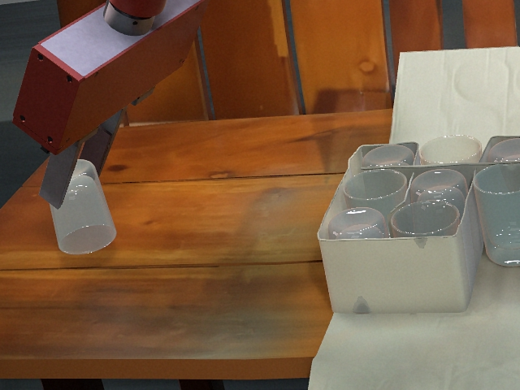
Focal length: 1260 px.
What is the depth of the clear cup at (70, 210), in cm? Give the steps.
Physical size ≈ 4.5 cm
Edge pixels: (52, 216), (105, 199)
Apparent size = √((105 − 52)² + (216 − 199)²) = 56 px
Depth = focal length × physical size ÷ apparent size = 1260 × 4.5 ÷ 56 = 101.2 cm
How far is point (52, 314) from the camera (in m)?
1.015
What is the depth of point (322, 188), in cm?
112.3
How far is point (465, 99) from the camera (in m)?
1.110
